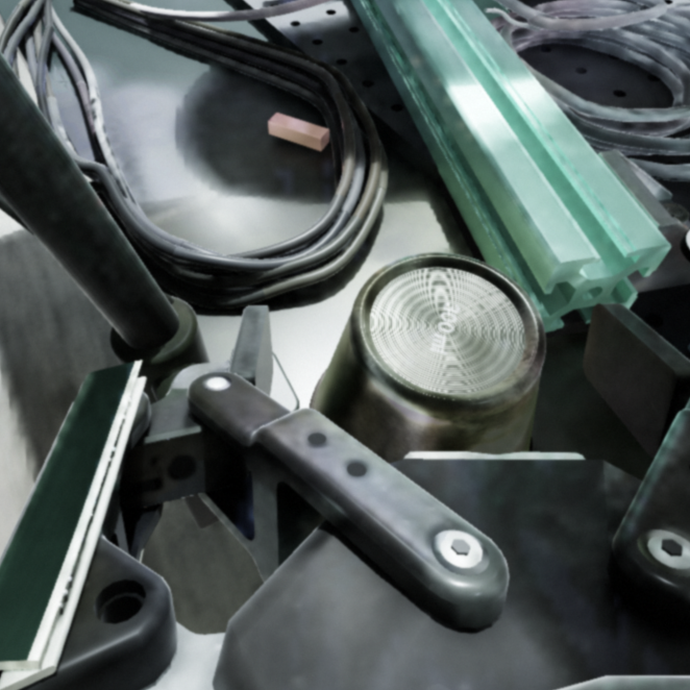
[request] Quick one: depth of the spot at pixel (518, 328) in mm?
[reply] 151
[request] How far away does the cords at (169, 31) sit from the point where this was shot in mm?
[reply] 321
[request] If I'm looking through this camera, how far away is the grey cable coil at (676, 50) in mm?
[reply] 297
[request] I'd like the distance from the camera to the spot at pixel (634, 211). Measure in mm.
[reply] 193
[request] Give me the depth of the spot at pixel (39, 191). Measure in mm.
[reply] 101
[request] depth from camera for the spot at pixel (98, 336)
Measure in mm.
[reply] 1117
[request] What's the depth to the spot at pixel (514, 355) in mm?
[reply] 146
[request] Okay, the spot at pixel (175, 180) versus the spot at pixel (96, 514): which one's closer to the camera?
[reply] spot at pixel (96, 514)
